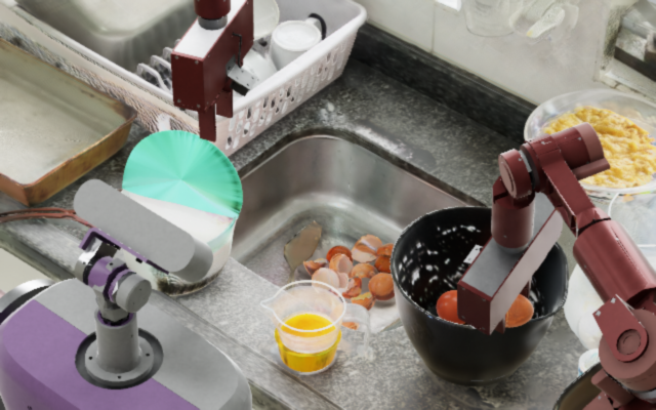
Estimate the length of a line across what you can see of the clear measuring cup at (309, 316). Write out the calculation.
Real size: about 13.1 cm
Edges: (268, 318), (368, 314)
Apparent size = sqrt((368 - 268)^2 + (318 - 314)^2) = 100 px
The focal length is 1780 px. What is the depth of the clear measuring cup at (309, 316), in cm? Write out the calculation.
Depth = focal length * real size / apparent size = 1780 * 13.1 / 100 = 233.2 cm
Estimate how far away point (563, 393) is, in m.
2.109
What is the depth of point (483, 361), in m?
2.248
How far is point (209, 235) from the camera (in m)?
2.475
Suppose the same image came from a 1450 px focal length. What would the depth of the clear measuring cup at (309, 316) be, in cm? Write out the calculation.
Depth = focal length * real size / apparent size = 1450 * 13.1 / 100 = 189.9 cm
